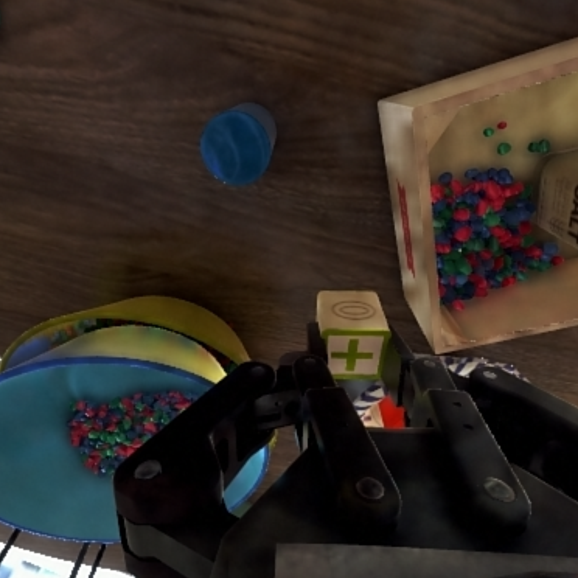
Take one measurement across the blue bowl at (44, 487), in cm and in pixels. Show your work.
Physical size ≈ 14.9 cm
Opposite edges: (3, 523), (128, 326)
Apparent size = √((128 − 3)² + (523 − 326)²) = 233 px
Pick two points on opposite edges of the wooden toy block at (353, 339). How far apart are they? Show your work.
Physical size ≈ 4.1 cm
Opposite edges: (353, 290), (353, 379)
Apparent size = 379 − 290 = 89 px
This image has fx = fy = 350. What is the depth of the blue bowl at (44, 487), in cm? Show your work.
Distance from the camera = focal length × physical size / apparent size = 350 × 14.9 / 233 = 22.4 cm
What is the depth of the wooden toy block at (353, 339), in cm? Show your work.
Distance from the camera = focal length × physical size / apparent size = 350 × 4.1 / 89 = 16.1 cm
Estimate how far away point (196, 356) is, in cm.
20.4
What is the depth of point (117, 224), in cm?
22.5
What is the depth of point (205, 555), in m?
0.07
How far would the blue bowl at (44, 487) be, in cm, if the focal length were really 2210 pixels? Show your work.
Distance from the camera = focal length × physical size / apparent size = 2210 × 14.9 / 233 = 141.3 cm
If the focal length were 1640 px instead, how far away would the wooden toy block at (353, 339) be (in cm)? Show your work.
Distance from the camera = focal length × physical size / apparent size = 1640 × 4.1 / 89 = 75.6 cm
